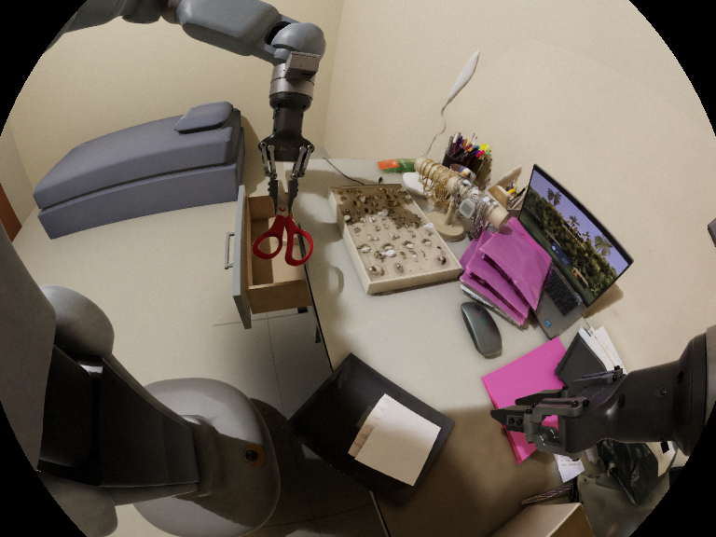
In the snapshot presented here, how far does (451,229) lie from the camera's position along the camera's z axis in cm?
57.1

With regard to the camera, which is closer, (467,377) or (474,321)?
(467,377)

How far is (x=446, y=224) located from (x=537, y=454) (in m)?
0.507

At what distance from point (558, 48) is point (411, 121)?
0.800 metres

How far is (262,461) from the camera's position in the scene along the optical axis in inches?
22.39

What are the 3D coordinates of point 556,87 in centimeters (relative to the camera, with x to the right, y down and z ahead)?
(53.8, -49.3, 44.7)

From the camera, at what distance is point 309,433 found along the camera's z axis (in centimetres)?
26.5

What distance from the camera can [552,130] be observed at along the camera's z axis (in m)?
0.512

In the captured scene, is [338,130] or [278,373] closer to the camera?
[278,373]

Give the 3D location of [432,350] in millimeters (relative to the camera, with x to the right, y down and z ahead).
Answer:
(113, 124, 377)

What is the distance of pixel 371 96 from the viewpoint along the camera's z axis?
4.661 feet

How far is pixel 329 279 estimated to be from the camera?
1.442 feet

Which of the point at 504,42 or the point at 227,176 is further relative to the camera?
the point at 227,176

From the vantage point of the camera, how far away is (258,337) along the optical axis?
3.614 feet

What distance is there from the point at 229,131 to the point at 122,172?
32.68 inches

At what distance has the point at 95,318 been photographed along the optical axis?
0.627 ft

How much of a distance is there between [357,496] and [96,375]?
3.108 feet

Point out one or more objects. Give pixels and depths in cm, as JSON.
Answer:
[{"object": "dark grey computer mouse", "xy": [490, 341], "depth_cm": 37.6}, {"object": "flat black envelope", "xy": [351, 386], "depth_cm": 31.3}, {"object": "red scissors", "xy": [282, 212], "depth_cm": 40.9}, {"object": "pink parcel", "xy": [524, 255], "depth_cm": 44.5}, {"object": "white paper card", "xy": [396, 439], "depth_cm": 27.0}, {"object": "beige ring tray", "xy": [372, 230], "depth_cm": 50.2}]
